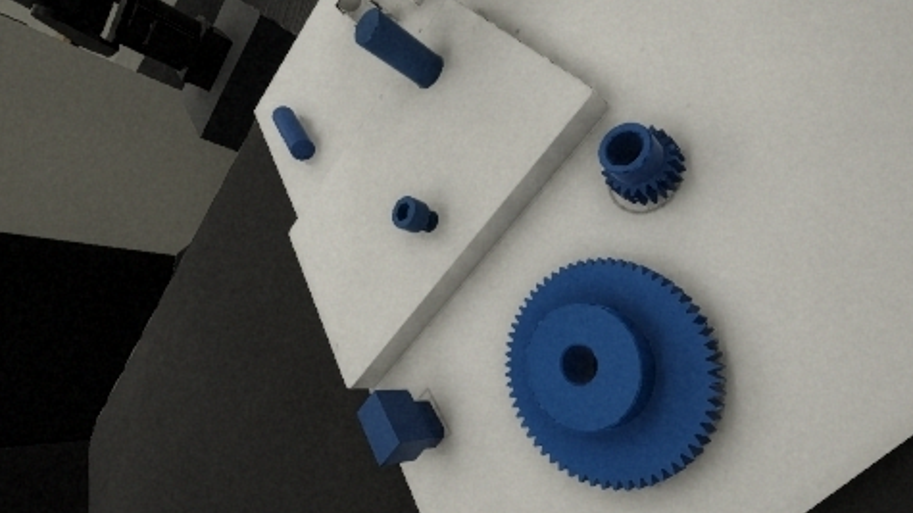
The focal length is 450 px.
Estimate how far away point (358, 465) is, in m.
0.199
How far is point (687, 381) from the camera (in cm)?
11.2
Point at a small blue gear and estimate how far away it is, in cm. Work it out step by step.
Position in the image: (646, 156)
Opposite edges: (635, 123), (648, 199)
Size in the image = sqrt((648 - 635)^2 + (199 - 123)^2) = 77 px
Real size: about 2.2 cm
Distance = focal length * real size / size in the image = 450 * 2.2 / 77 = 12.9 cm
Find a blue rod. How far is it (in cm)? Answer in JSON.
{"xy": [304, 148], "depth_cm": 27.6}
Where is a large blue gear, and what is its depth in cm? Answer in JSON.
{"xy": [621, 414], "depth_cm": 11.0}
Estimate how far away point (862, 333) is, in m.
0.101
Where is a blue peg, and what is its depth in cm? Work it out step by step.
Position in the image: (377, 43)
Opposite edges: (359, 20), (439, 76)
Size in the image = sqrt((439 - 359)^2 + (76 - 20)^2) = 98 px
Real size: about 3.9 cm
Distance = focal length * real size / size in the image = 450 * 3.9 / 98 = 17.9 cm
